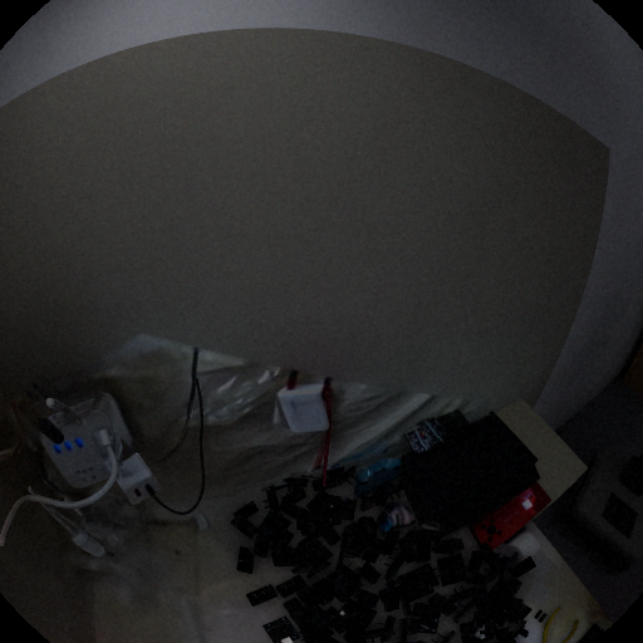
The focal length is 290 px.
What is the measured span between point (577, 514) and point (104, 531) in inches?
58.79

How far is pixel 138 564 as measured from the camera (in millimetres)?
285

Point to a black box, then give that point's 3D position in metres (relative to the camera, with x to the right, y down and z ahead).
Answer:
(446, 491), at (0.192, 0.261, 0.364)

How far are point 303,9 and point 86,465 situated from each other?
21.99 inches

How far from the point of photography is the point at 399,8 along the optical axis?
0.195 m

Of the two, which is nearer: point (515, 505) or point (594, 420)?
point (515, 505)

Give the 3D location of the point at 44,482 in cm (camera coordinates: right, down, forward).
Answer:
(-41.7, 24.3, 24.2)

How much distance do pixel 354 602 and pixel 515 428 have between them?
1.597ft

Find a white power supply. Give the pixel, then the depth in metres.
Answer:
(294, 420), 0.336 metres

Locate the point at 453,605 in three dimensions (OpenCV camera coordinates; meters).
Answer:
(0.186, 0.398, 0.233)

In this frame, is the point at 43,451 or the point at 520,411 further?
the point at 520,411

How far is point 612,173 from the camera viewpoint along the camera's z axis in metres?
0.419

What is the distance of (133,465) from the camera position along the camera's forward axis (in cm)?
23.8

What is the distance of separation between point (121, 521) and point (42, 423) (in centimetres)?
33.0

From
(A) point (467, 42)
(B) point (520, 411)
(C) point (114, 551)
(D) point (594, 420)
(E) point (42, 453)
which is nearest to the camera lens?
(A) point (467, 42)

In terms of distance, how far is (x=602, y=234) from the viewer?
507mm

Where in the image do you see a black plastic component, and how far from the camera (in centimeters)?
(340, 626), 23.2 centimeters

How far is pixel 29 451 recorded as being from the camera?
235 millimetres

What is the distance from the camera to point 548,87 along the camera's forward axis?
0.916ft

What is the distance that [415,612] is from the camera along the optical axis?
0.793 feet
